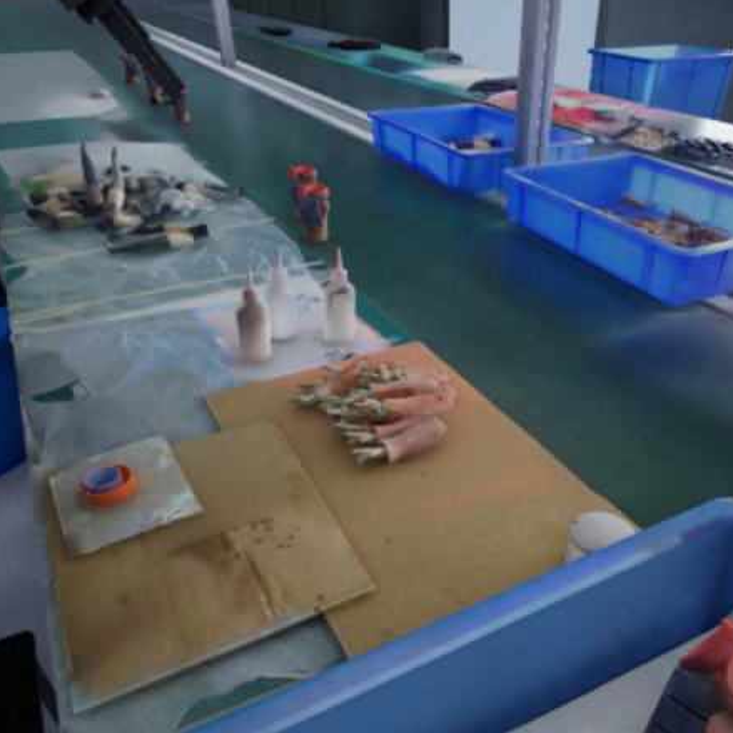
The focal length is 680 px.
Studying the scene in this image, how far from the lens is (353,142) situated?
5.620 ft

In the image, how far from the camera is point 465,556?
459 mm

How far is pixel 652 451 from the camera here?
585 millimetres

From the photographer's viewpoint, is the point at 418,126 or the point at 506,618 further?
the point at 418,126

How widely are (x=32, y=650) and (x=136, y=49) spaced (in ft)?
2.467

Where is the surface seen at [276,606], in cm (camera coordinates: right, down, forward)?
(-5.7, 15.6, 43.0)

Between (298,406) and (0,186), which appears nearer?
(298,406)

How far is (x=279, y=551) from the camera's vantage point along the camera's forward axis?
0.474m

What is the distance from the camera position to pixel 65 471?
0.576 m

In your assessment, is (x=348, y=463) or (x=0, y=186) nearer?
(x=348, y=463)

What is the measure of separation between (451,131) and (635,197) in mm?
560

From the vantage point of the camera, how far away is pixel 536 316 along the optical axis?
844 mm

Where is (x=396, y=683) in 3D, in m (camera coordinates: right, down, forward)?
(0.014, 0.146, 0.295)

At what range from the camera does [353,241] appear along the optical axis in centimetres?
110.8

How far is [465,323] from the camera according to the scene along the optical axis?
0.836m

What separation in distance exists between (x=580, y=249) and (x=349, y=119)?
1.140 meters

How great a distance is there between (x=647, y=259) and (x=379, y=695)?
0.724m

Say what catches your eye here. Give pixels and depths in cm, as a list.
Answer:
- blue crate (551, 212): 103.2 cm
- thin tan board (111, 642): 42.0 cm
